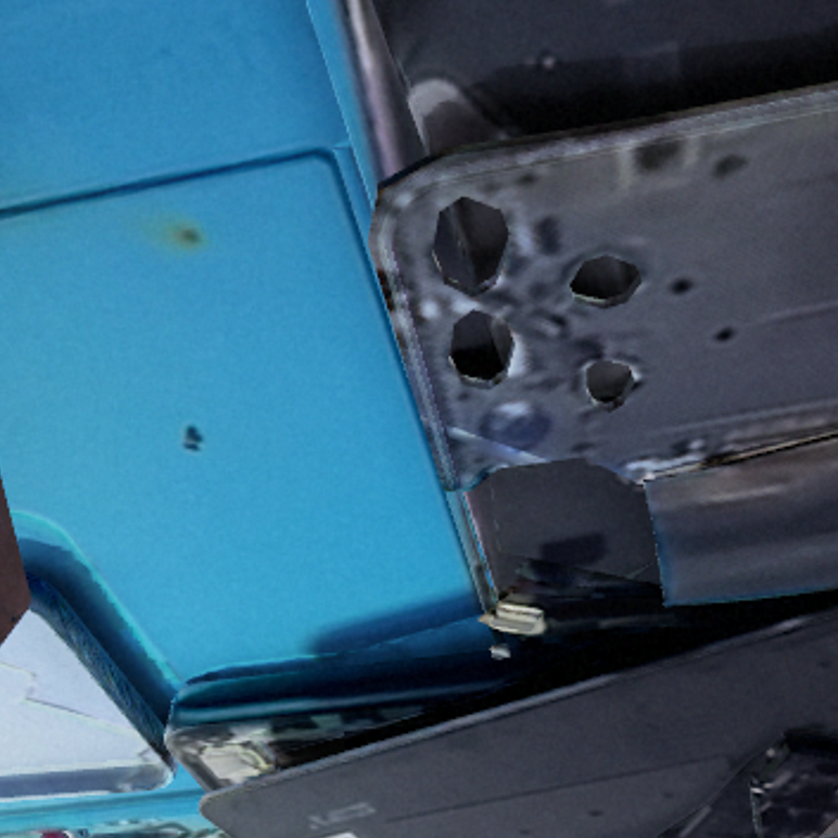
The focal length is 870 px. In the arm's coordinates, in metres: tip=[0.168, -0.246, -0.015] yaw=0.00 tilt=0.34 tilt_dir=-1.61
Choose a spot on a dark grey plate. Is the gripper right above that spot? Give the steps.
Dark grey plate: pixel (758, 255)
Where the gripper would land: (456, 302)
Error right in the image ≈ 0.031 m
Error up in the image ≈ 0.005 m
Image right, in the arm's axes = (cos(yaw), sin(yaw)) = (cos(0.00), sin(0.00)) = (1.000, 0.000)
Image up, in the arm's axes = (-sin(yaw), cos(yaw)) = (0.000, 1.000)
Move = error right · image right + error up · image up = 0.031 · (1.000, 0.000) + 0.005 · (0.000, 1.000) = (0.031, 0.005) m
Goal = tip + move = (0.168, -0.246) + (0.031, 0.005) = (0.199, -0.241) m
Length of the move = √(0.031² + 0.005²) = 0.031 m
Lined up (within 0.02 m)? 0.031 ≥ 0.02, so no
